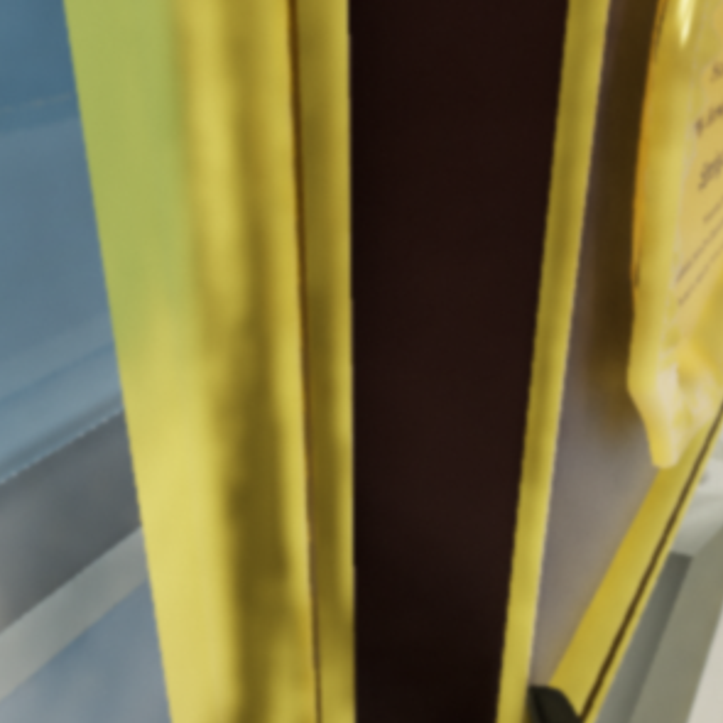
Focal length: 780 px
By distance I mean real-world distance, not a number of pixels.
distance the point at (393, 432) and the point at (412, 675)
1.0 in
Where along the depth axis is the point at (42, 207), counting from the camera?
5.3 in
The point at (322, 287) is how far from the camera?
1.6 in
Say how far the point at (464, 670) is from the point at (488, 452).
1.0 in
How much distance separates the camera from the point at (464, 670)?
3.0 in
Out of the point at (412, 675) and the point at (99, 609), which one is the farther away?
The point at (99, 609)
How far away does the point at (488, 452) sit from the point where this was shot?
2.5 in
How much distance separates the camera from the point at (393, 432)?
2.2 in
